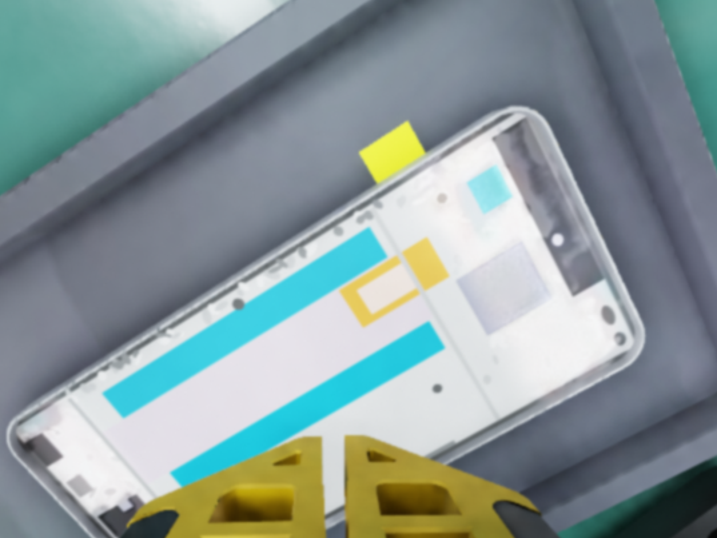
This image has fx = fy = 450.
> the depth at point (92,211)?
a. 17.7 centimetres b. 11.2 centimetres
b
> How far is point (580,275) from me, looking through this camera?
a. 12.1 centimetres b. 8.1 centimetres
a
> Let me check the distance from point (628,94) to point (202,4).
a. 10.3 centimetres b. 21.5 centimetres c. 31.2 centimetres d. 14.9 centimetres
a
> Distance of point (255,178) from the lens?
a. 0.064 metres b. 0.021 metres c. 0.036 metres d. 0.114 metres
d
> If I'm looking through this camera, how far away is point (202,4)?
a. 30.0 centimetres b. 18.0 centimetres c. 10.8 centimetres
c
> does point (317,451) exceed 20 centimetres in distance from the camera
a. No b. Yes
a
